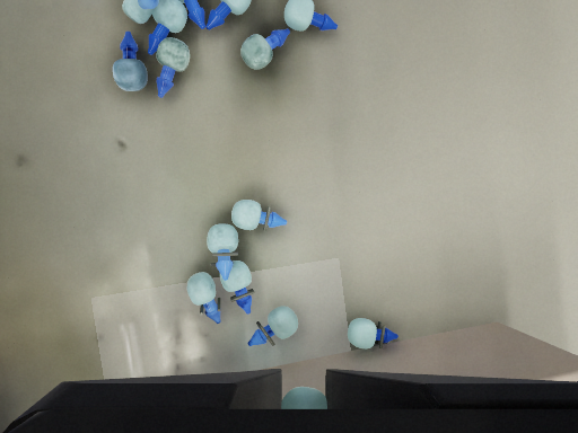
the pale rounded knob at (173, 9) distance along gripper axis (cm):
6.1
fingertip-to-cyan rounded cap at (241, 282) distance (cm):
7.0
claw alignment to the pale rounded knob at (173, 9) (cm; use signs: + is right and up):
[-4.9, 12.5]
